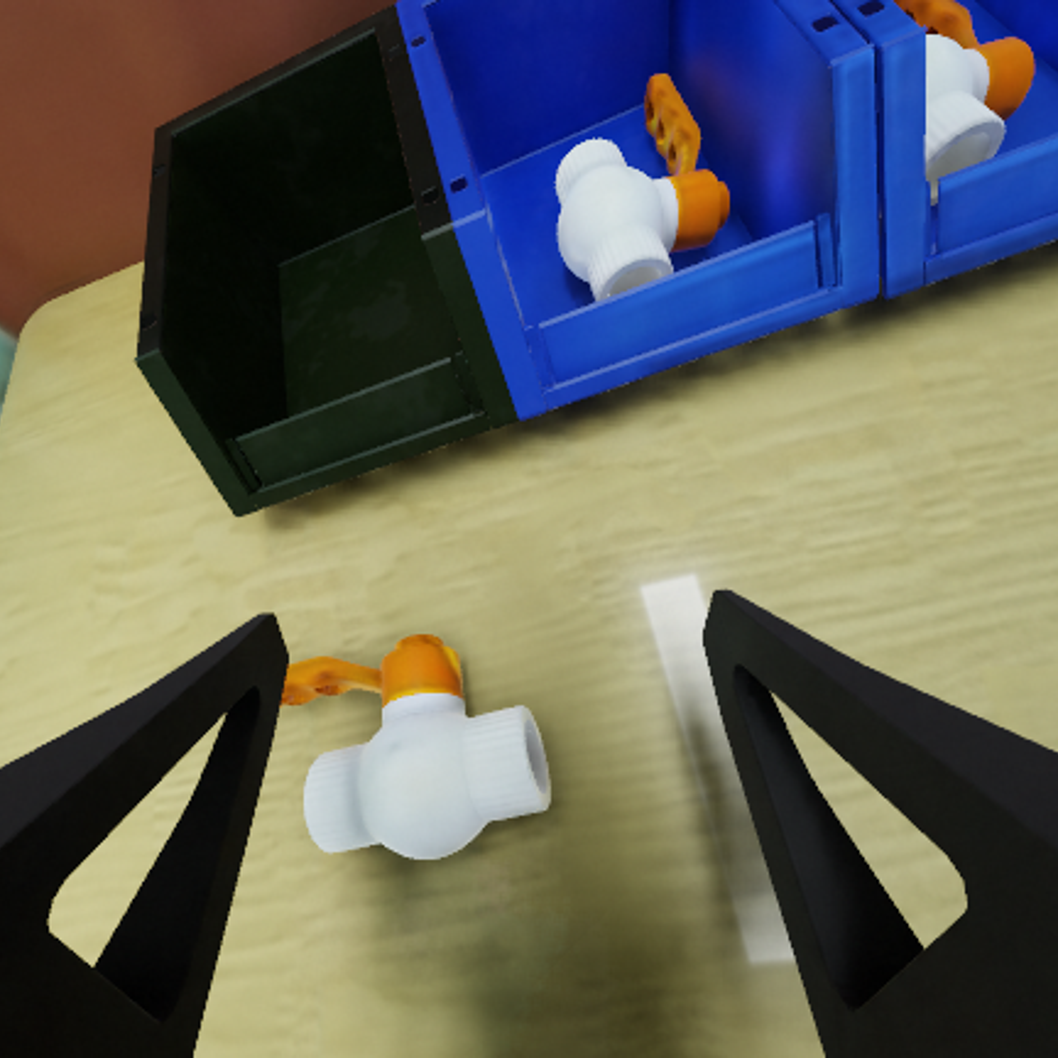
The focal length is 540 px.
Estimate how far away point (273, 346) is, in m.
0.273
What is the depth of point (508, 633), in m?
0.199
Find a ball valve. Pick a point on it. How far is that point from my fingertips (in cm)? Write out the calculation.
Where the fingertips would meet: at (491, 625), depth ≈ 11.4 cm
Ball valve: at (596, 187), depth ≈ 20.2 cm
Ahead = object depth − fingertip depth = 20.2 − 11.4 = 8.8 cm
Right of the fingertips ≈ 4.1 cm
Down from the fingertips ≈ -14.7 cm
Total distance = √(ahead² + right² + down²) = √(8.8² + 4.1² + (-14.7)²) = 17.6 cm
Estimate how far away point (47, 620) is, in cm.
26.8
